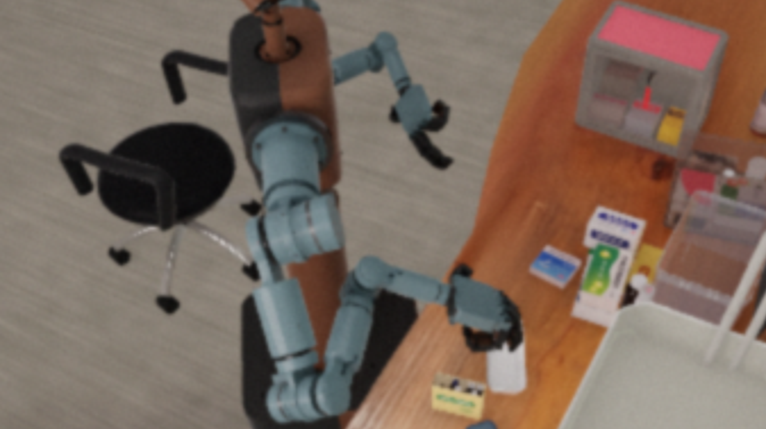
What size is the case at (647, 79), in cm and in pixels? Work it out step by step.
Real size ~ 31.7 cm
Endpoints: (629, 142), (667, 13)
Size in pixels = sqrt((667 - 629)**2 + (142 - 13)**2) = 134 px
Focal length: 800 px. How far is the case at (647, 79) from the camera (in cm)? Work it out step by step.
Distance = focal length * real size / size in pixels = 800 * 31.7 / 134 = 189.3 cm
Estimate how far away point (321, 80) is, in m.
1.462
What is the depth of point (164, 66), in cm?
265.3
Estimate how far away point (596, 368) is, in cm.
127.7
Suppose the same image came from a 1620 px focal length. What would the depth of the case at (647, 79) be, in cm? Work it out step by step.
Distance = focal length * real size / size in pixels = 1620 * 31.7 / 134 = 383.2 cm
